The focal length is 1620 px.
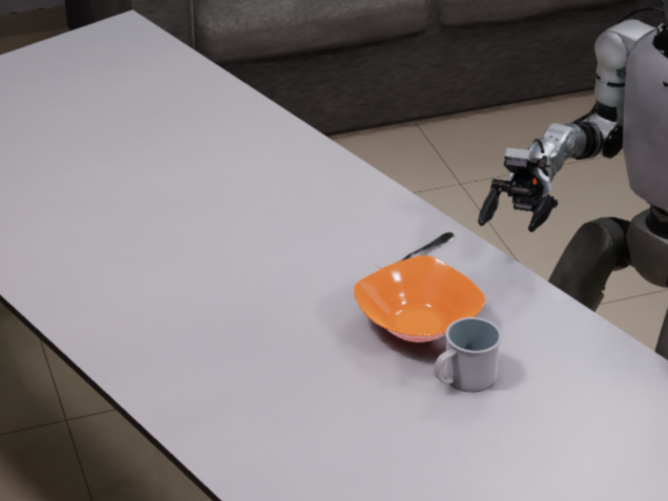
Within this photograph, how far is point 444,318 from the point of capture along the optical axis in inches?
104.48

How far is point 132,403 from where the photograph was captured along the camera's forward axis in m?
2.489

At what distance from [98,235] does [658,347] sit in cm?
100.7

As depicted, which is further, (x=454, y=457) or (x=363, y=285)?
(x=363, y=285)

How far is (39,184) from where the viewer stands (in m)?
2.977

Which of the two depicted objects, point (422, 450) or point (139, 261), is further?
point (139, 261)

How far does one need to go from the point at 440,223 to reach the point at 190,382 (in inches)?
23.74

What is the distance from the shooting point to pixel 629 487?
234.8 cm

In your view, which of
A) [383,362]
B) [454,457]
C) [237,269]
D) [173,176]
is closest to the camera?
[454,457]

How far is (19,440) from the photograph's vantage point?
351.8 centimetres

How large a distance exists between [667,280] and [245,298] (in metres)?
0.774

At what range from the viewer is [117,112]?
3.183 metres

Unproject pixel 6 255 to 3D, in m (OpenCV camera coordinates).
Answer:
(-0.562, 0.009, 2.797)

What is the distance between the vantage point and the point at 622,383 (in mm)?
2535

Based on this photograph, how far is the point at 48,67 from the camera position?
3324 millimetres

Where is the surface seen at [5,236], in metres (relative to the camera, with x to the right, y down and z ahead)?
(-0.573, -0.024, 2.842)

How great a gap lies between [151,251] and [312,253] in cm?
27.8

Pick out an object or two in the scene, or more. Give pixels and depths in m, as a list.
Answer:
- orange bowl (395,293): 2.677 m
- grey cup (467,356): 2.474 m
